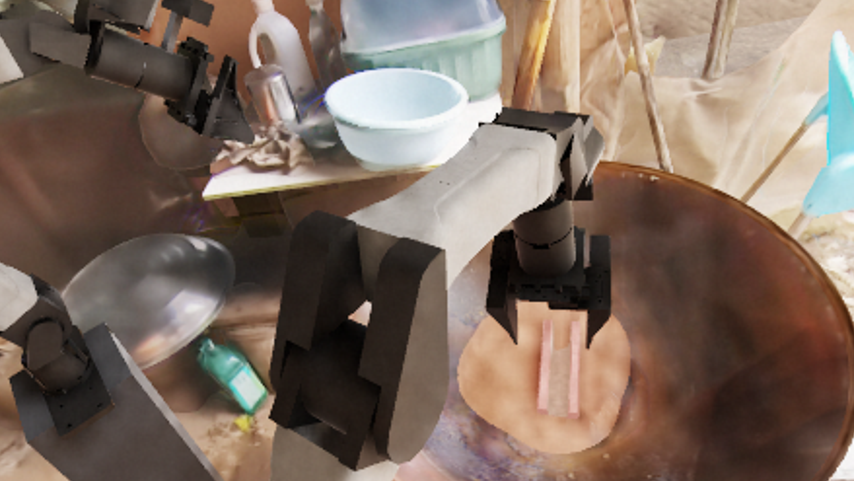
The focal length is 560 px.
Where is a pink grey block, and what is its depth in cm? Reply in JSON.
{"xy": [553, 398], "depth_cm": 66.2}
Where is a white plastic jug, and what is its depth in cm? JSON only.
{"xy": [284, 39], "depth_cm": 122.3}
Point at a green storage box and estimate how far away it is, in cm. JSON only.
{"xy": [469, 65], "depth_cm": 110.8}
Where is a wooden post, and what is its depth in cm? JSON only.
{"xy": [557, 86], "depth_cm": 115.2}
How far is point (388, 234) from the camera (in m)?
0.309
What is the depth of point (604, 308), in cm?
54.5
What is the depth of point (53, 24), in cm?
56.6
